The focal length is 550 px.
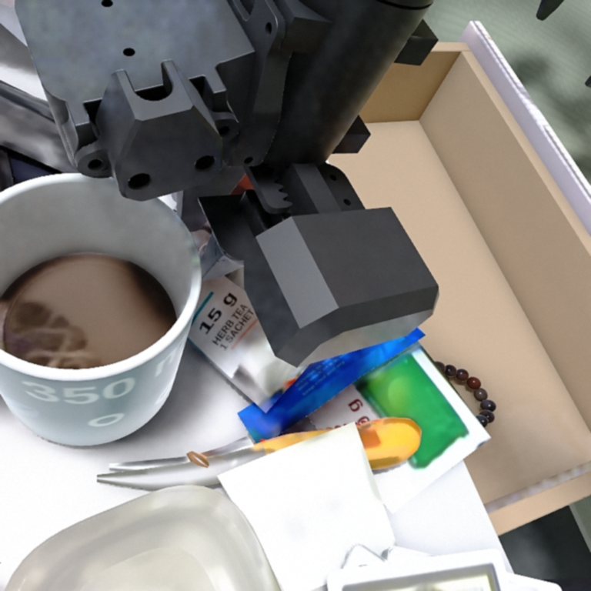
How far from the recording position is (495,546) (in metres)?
0.277

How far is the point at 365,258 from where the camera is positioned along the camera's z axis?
0.574 ft

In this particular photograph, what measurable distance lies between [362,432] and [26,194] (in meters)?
0.179

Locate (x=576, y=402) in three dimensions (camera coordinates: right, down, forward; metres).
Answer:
(0.254, 0.096, 0.501)

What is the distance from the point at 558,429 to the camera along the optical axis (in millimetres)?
485

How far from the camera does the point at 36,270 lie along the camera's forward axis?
0.234 m

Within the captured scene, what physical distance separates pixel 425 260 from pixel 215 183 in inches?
12.72

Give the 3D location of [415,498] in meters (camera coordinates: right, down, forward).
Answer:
(0.060, 0.102, 0.278)

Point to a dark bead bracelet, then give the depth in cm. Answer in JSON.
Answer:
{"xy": [480, 395], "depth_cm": 46.9}

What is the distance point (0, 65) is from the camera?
1.105 feet

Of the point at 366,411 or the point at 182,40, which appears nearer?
the point at 182,40

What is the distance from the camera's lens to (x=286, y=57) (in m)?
0.155

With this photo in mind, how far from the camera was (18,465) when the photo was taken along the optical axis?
0.236 metres

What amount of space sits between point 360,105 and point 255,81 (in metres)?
0.043

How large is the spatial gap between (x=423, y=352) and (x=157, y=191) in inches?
7.89

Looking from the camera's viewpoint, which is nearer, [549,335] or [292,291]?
[292,291]

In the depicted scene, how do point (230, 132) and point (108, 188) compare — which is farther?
point (108, 188)

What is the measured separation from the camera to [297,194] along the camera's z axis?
0.194 meters
